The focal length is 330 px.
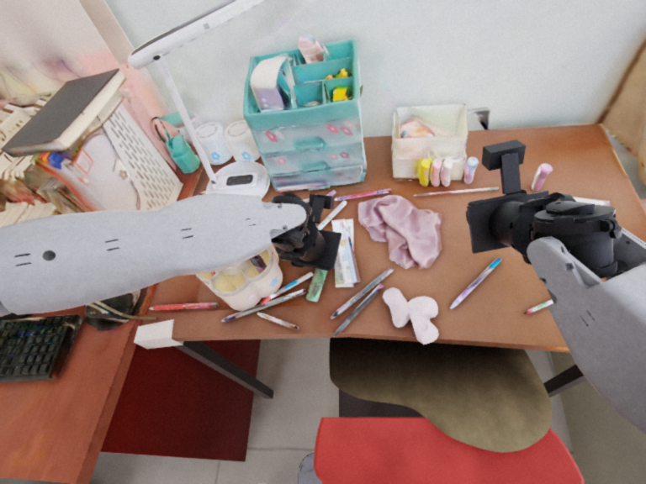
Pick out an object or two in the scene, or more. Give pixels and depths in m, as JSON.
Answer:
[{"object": "black keyboard", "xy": [50, 350], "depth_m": 0.648}, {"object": "light green block", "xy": [319, 278], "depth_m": 0.666}, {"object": "dusty pink cloth", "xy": [412, 238], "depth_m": 0.670}, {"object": "black hardcover book", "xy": [55, 124], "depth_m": 0.567}, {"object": "teal drawer organizer", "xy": [310, 149], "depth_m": 0.720}]

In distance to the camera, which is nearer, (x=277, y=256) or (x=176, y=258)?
(x=176, y=258)

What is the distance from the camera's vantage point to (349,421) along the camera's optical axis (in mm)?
548

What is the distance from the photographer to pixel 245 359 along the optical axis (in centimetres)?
125.0

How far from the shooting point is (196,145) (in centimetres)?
73.8

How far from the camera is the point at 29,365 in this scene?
637 millimetres

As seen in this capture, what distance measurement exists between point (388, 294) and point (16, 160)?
0.846 m

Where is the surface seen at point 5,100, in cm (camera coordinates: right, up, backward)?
(-70.2, 31.3, -73.1)

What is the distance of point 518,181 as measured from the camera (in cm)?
41.1

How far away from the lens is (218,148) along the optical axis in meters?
0.900

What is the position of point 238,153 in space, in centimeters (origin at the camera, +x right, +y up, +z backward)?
(-22.8, 23.9, -89.2)

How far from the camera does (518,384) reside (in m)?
0.546

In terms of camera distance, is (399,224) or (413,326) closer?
(413,326)

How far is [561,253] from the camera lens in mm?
290

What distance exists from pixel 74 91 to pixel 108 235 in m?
0.476

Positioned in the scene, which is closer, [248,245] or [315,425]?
[248,245]

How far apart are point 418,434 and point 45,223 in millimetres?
571

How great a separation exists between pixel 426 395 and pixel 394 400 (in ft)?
0.176
